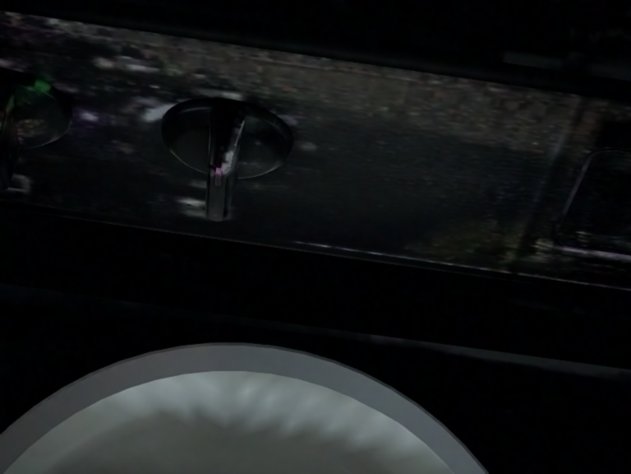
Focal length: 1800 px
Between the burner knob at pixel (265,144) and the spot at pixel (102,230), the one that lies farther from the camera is the spot at pixel (102,230).
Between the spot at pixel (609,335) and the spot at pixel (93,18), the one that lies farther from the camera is the spot at pixel (609,335).
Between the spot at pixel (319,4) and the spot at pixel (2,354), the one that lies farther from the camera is the spot at pixel (2,354).
